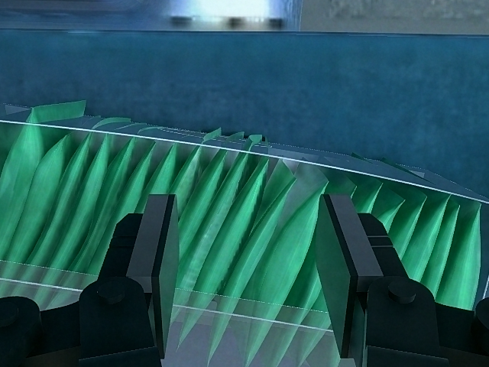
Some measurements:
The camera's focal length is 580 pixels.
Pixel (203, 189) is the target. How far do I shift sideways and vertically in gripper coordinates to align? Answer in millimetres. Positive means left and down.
[15, 35]
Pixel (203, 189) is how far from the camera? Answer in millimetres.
244
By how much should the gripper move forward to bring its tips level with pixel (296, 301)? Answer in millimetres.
79
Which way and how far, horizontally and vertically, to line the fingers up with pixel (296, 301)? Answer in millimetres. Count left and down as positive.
[-25, 86]
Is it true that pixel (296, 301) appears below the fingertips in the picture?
yes
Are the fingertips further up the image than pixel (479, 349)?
yes
